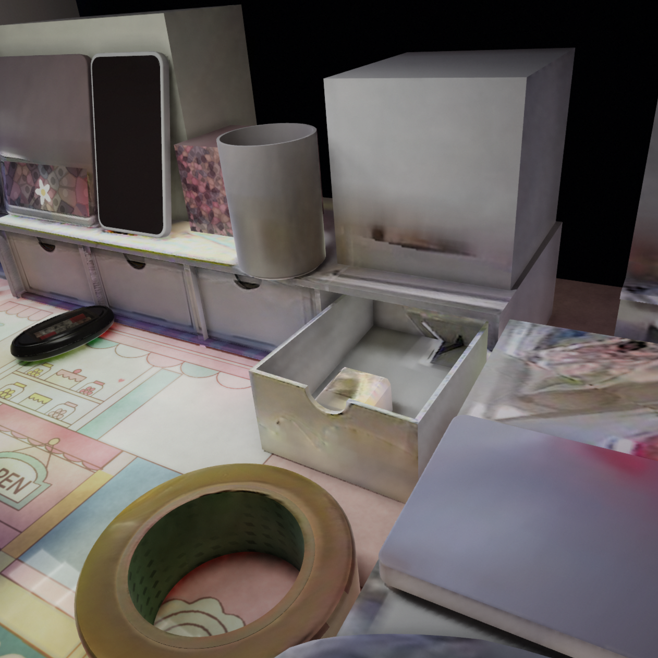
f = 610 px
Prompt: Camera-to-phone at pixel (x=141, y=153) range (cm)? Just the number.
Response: 48.1

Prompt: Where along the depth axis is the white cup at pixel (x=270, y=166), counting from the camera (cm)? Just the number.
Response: 36.5

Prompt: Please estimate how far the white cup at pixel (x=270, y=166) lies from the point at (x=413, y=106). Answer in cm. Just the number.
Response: 9.0

